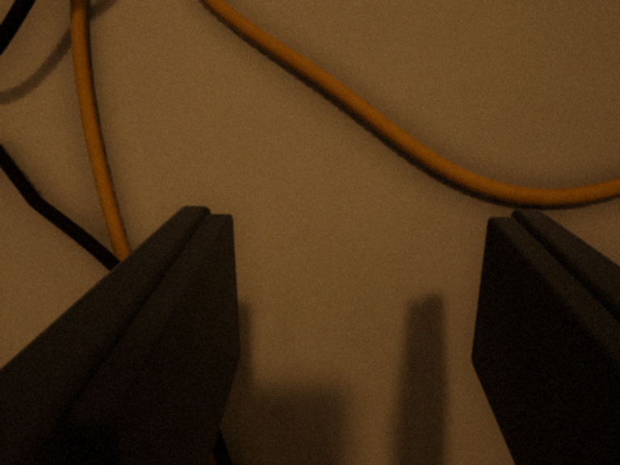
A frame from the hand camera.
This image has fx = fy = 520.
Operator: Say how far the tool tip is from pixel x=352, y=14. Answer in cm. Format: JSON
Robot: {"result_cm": 7.1}
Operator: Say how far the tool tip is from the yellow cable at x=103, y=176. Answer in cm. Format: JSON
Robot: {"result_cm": 7.4}
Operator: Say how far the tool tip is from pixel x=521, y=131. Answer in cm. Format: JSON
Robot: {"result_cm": 6.1}
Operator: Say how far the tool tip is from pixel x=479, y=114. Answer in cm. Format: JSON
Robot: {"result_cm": 5.9}
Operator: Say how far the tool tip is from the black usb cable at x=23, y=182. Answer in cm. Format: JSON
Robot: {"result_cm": 8.8}
